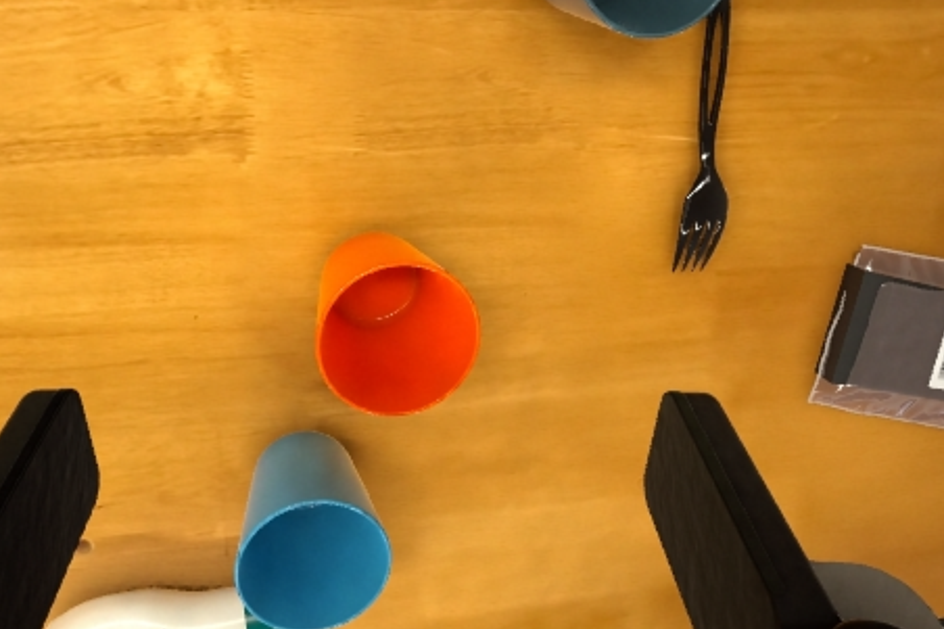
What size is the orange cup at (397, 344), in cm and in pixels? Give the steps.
Actual size ≈ 8.9 cm
Endpoints: (397, 236), (397, 415)
Size in the image = 415 − 236 = 179 px
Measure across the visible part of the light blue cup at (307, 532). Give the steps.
Actual size ≈ 7.4 cm
Endpoints: (244, 520), (390, 549)
Size in the image = √((390 − 244)² + (549 − 520)²) = 149 px
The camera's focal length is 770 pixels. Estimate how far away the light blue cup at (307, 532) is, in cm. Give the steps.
Depth = focal length × actual size / size in the image = 770 × 7.4 / 149 = 38.2 cm
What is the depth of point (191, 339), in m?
0.419
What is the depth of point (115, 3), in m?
0.367
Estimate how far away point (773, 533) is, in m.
0.088
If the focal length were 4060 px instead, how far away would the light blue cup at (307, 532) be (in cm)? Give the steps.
Depth = focal length × actual size / size in the image = 4060 × 7.4 / 149 = 201.6 cm
